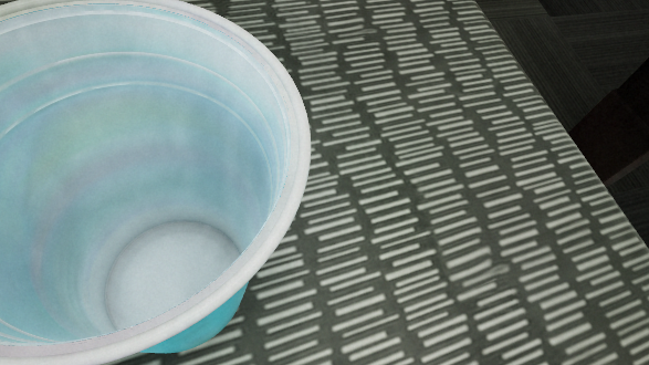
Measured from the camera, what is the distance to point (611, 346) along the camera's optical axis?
21.0 cm

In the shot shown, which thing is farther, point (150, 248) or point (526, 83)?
point (526, 83)

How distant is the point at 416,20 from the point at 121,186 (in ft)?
0.785

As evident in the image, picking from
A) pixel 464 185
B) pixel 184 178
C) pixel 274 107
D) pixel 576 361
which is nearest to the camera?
pixel 274 107

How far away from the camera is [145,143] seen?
6.21 inches

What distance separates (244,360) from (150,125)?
107 millimetres

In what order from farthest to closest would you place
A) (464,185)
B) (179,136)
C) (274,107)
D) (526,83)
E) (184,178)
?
(526,83)
(464,185)
(184,178)
(179,136)
(274,107)

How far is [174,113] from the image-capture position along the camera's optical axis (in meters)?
0.147

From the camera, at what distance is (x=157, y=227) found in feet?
0.670

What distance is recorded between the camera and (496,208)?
0.240 metres

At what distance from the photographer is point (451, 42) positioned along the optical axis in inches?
11.98

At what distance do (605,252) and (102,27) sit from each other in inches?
10.56

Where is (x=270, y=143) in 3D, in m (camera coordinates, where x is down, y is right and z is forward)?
(-0.011, -0.016, 0.122)

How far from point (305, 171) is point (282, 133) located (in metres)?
0.018

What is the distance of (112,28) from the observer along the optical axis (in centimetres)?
11.9

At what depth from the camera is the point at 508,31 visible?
1.250m

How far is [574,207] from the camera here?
0.249 meters

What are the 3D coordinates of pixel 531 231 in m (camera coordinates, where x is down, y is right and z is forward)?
(0.028, 0.119, 0.236)

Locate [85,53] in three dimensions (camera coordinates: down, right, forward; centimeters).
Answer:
(-3.7, -6.9, 12.3)

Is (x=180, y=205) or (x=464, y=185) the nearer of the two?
(x=180, y=205)

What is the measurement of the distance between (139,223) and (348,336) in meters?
0.111

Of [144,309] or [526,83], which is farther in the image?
[526,83]

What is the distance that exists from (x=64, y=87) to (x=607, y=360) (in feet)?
0.863
